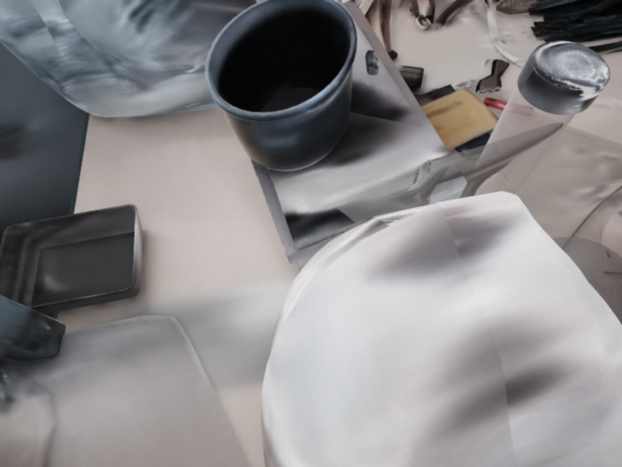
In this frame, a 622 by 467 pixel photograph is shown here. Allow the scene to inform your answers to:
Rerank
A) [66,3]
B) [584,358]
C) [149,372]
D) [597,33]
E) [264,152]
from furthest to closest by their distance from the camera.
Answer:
[597,33] → [66,3] → [149,372] → [264,152] → [584,358]

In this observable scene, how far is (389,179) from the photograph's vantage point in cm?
41.4

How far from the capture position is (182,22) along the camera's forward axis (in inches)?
22.04

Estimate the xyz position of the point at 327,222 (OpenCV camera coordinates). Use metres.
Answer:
(0.017, -0.011, 0.404)

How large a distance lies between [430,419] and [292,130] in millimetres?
267

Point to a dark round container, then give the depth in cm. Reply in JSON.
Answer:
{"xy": [304, 78], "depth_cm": 47.5}

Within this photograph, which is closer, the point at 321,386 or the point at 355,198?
the point at 321,386

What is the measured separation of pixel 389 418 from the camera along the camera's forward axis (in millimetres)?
164

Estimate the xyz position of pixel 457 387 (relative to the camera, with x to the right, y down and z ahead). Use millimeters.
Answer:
(59, 62, 160)

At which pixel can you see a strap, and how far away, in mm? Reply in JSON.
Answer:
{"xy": [587, 12], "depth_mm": 684}

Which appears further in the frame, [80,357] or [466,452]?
[80,357]

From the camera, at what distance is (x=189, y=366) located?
0.46m

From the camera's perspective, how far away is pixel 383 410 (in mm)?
165

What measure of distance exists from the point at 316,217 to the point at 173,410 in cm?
26.3

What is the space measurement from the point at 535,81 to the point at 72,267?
576 millimetres

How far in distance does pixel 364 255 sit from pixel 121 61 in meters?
0.50

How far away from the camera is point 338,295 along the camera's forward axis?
7.51 inches

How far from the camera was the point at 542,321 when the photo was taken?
0.16 metres

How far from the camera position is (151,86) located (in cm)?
55.7
